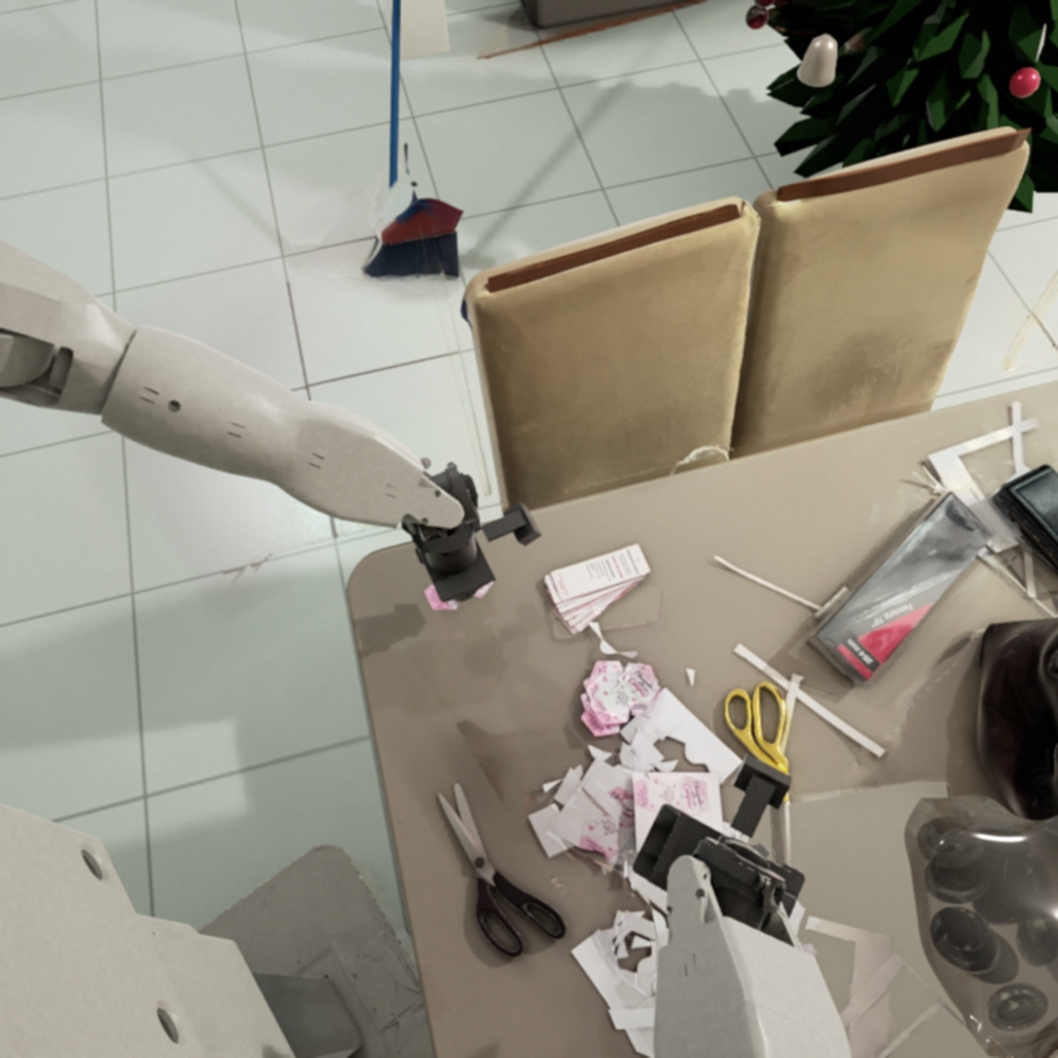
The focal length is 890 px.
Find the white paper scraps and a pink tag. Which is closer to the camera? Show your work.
White paper scraps: at (941, 462), depth ≈ 123.0 cm
Pink tag: at (607, 701), depth ≈ 107.7 cm
Depths: 107.7 < 123.0
Closer: pink tag
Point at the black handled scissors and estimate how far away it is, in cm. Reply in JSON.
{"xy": [468, 826], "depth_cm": 102.2}
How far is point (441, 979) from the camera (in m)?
0.953
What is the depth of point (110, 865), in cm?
63.9
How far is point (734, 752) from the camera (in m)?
1.057
